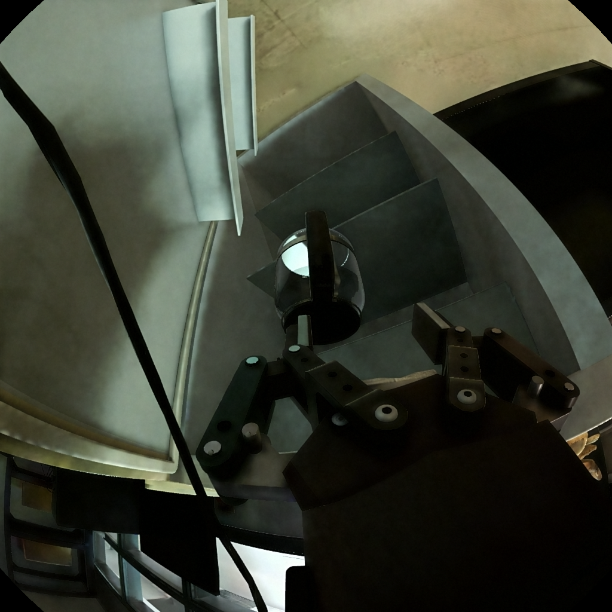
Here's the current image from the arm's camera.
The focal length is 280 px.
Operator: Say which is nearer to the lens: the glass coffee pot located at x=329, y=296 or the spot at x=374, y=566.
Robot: Of the glass coffee pot located at x=329, y=296 and the spot at x=374, y=566, nearest the camera position is the spot at x=374, y=566.
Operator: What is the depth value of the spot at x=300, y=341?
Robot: From where the picture was taken, the spot at x=300, y=341 is about 12.9 centimeters away.
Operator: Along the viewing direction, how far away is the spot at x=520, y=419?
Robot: The spot at x=520, y=419 lies at roughly 6.5 centimeters from the camera.
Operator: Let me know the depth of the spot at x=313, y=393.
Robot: The scene depth at the spot at x=313, y=393 is 9.6 centimeters.
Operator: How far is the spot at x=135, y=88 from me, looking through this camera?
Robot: The depth of the spot at x=135, y=88 is 18.2 centimeters.
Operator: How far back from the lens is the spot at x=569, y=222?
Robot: The distance between the lens and the spot at x=569, y=222 is 53.7 centimeters.
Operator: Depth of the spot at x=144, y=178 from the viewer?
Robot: Looking through the camera, the spot at x=144, y=178 is about 24.7 centimeters away.
